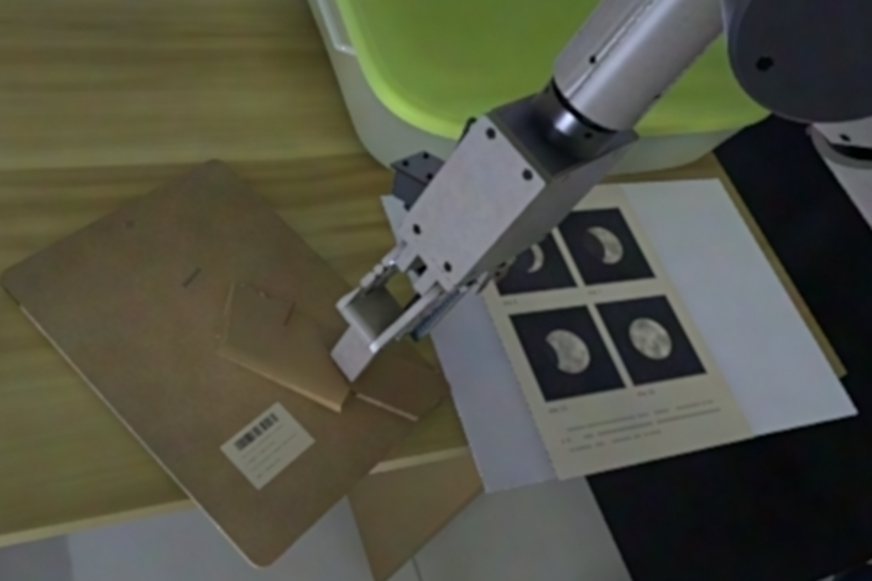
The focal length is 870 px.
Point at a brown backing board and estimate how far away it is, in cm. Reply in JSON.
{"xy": [262, 329], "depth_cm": 49.6}
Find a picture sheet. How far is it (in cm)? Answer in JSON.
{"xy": [586, 347], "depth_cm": 56.3}
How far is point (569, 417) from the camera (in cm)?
52.8
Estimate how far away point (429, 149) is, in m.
0.566
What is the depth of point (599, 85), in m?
0.338
